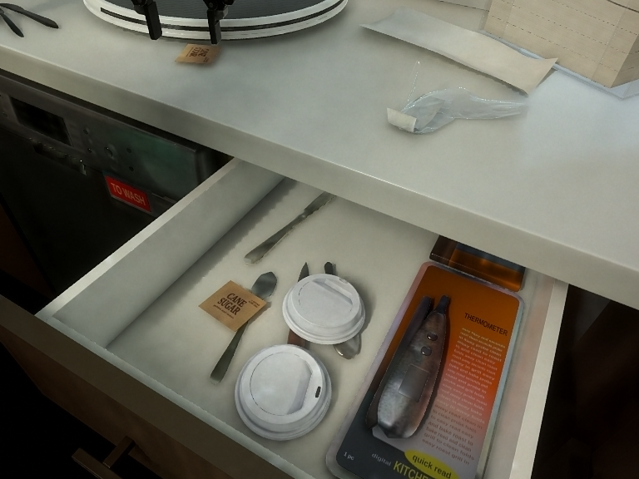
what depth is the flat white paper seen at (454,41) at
70.9 cm
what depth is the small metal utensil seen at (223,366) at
45.6 cm
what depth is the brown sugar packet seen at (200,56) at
61.8 cm
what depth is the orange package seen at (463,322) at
50.5 cm
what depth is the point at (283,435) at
40.4 cm
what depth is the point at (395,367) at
44.5 cm
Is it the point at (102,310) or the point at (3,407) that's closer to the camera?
The point at (102,310)
